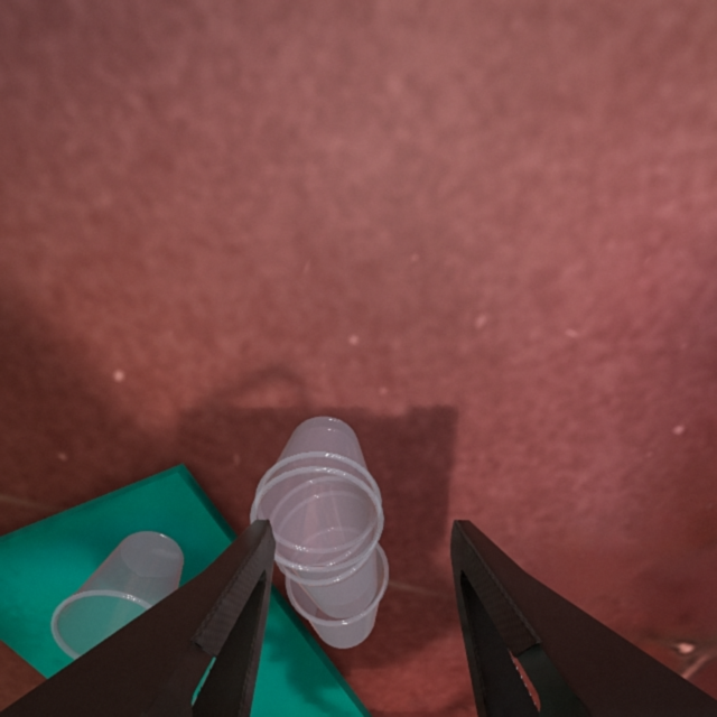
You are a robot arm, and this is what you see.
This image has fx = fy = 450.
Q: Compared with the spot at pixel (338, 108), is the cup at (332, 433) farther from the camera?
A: Yes
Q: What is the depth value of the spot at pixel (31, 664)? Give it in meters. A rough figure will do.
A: I'd estimate 0.22 m.
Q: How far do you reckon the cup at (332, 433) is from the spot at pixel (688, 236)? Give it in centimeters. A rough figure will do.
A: Approximately 14 cm.
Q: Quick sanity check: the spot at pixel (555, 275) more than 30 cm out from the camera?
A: No
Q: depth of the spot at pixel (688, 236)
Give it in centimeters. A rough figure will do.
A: 15 cm.
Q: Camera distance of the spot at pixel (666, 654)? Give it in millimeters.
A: I'd say 232 mm.
